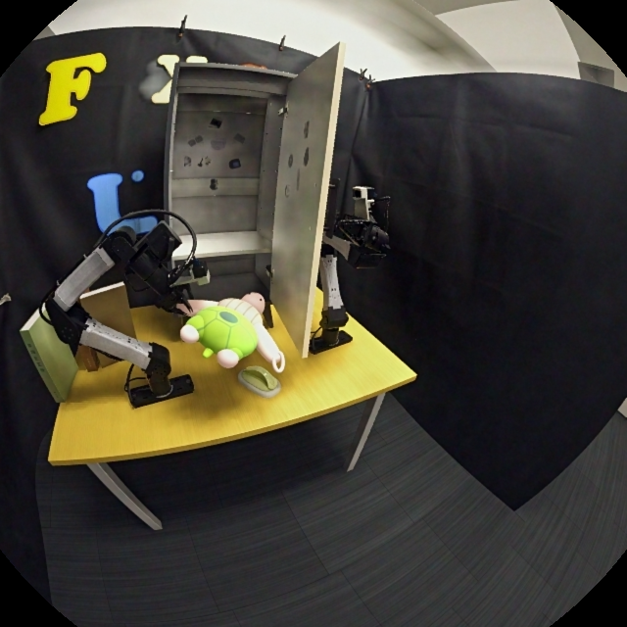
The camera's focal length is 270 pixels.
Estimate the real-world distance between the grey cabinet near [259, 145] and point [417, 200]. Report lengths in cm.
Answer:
82.0
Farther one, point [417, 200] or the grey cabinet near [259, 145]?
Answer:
point [417, 200]
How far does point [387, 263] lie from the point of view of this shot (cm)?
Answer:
154.0
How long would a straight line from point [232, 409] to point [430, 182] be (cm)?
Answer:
130.9
